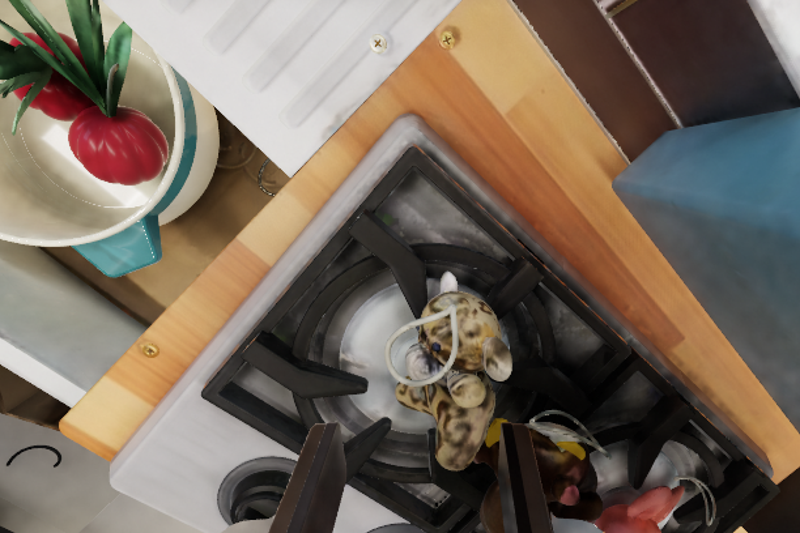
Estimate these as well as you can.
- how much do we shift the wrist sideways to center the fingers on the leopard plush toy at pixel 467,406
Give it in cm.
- 1.4 cm right.
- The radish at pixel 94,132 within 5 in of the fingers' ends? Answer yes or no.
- No.
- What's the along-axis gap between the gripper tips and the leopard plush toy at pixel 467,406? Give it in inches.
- ~0.9 in.
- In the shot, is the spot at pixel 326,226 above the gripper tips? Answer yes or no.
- Yes.
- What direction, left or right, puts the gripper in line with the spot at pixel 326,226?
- Left.
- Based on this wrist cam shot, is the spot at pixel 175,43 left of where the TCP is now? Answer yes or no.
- Yes.
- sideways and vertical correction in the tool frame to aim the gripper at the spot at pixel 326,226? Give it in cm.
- 4.3 cm left, 4.2 cm up.
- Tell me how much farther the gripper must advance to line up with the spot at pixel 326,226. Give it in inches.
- ~3.0 in.
